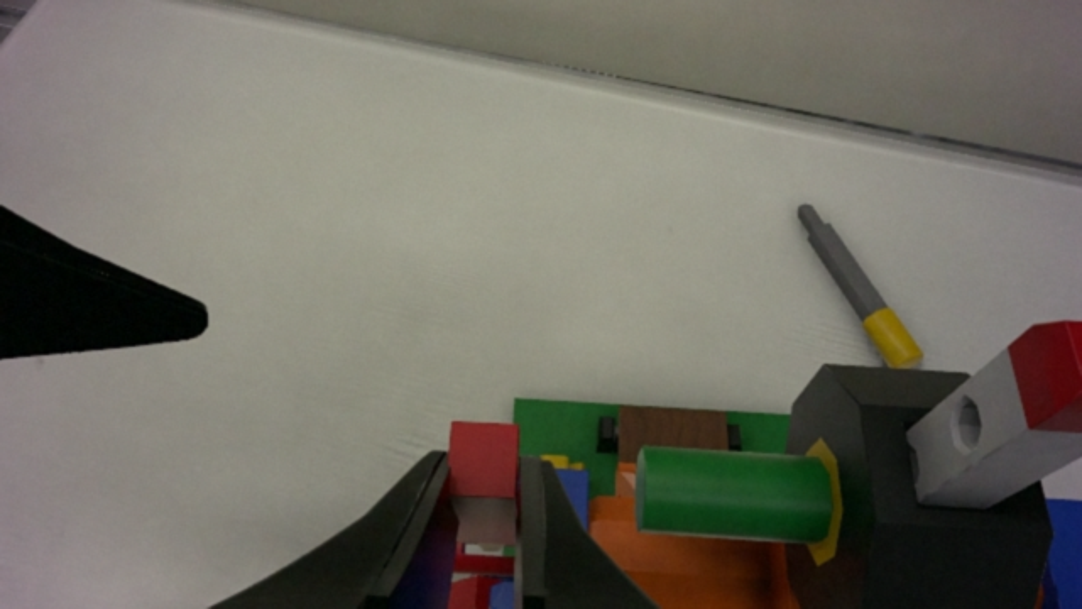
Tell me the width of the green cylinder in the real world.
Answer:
About 16mm
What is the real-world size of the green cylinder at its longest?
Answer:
About 35mm
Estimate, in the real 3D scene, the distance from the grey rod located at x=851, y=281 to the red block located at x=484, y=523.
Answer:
About 375mm
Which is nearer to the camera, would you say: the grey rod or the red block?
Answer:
The red block
